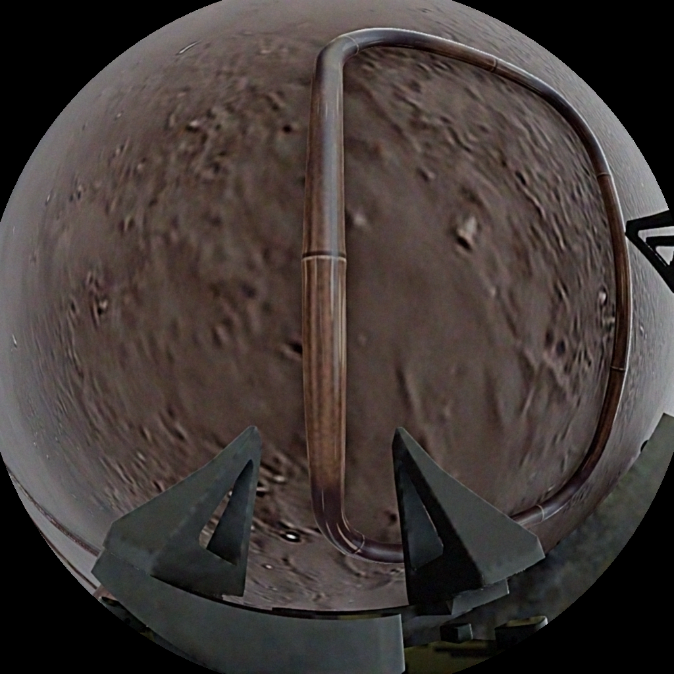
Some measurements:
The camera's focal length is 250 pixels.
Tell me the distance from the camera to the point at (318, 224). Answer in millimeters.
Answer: 108 mm
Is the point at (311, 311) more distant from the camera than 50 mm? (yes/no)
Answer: Yes
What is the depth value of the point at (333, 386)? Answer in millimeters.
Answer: 117 mm
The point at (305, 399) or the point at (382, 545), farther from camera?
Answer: The point at (382, 545)
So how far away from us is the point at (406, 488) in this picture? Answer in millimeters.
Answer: 85 mm
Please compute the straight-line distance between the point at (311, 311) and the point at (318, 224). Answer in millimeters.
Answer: 42 mm
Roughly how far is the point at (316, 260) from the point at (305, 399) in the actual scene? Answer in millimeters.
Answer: 69 mm
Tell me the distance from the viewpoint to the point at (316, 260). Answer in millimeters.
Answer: 109 mm
